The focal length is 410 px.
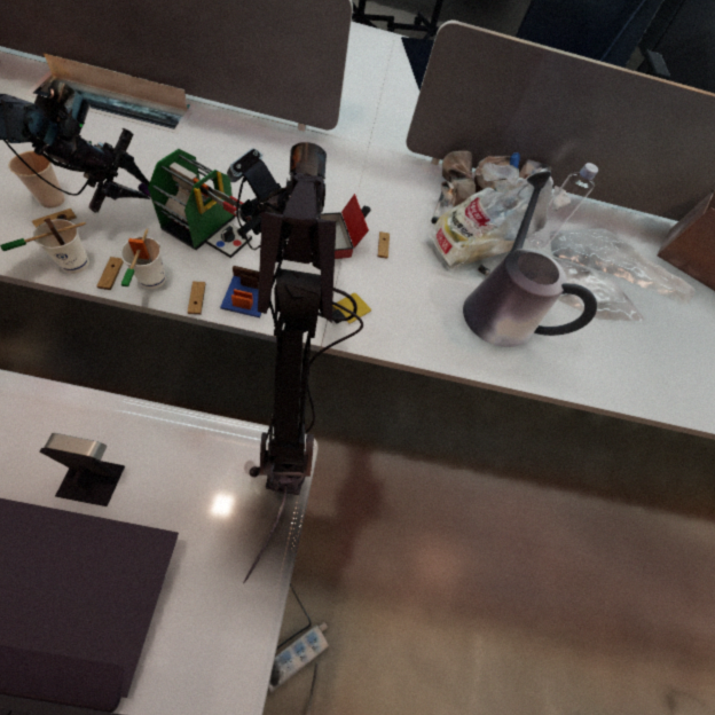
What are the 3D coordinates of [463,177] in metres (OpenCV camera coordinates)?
(0.287, -0.489, 1.113)

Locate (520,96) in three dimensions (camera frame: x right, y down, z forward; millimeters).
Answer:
(404, -646, 1018)

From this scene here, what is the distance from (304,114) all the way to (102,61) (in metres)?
0.56

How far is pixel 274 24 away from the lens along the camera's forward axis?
37.99 inches

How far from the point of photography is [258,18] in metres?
0.96

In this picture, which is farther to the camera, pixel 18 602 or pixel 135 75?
pixel 135 75

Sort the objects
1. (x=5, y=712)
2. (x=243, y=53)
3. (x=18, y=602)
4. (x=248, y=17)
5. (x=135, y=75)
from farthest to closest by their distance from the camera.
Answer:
(x=135, y=75) > (x=243, y=53) > (x=248, y=17) > (x=18, y=602) > (x=5, y=712)

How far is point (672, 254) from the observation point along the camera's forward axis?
1154 millimetres

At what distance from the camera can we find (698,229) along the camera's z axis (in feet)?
3.54

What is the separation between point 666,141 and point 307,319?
3.767ft

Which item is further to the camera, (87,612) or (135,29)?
(135,29)

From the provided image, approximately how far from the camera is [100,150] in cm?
76.9

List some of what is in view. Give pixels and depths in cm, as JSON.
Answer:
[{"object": "flat plastic bag", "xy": [614, 258], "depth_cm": 111.7}, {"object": "power strip", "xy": [282, 665], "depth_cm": 116.7}, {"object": "watering can", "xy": [509, 312], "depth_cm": 84.5}, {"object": "green rack", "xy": [209, 218], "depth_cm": 89.7}]

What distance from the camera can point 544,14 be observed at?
64.64 inches

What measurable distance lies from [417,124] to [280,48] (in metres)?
0.39

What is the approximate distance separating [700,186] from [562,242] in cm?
42.7

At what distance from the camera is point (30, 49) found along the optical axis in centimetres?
110.5

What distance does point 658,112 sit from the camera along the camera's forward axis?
100.1cm
